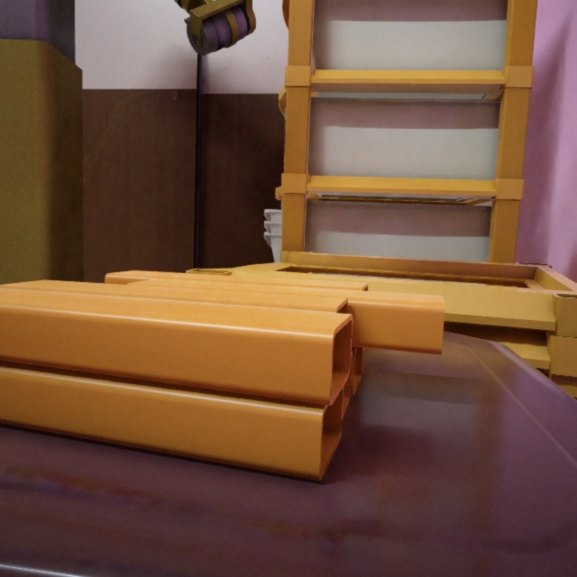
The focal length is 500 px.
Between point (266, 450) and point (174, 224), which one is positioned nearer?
point (266, 450)

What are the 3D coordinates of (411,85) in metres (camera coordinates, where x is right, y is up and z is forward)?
(0.166, 0.274, 0.673)

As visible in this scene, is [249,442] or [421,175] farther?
[421,175]

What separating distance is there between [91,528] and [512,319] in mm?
317

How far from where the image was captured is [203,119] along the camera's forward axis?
4.990 feet

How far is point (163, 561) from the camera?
0.322 ft

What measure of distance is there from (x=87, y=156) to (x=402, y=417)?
1592 mm

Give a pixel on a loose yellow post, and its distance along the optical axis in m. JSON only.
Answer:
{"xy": [249, 358], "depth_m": 0.132}

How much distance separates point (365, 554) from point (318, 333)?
1.98 inches

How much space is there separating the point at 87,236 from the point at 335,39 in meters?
1.14

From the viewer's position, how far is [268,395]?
133 millimetres

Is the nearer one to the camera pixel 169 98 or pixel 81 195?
pixel 81 195

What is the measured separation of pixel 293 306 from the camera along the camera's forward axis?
170mm

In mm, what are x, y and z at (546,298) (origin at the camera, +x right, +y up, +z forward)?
(184, -7, 357)

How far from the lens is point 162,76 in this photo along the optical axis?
1490 millimetres

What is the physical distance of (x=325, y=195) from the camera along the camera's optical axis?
2.988 ft

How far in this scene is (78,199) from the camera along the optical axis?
2.815 ft

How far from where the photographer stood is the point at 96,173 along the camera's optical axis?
5.106ft
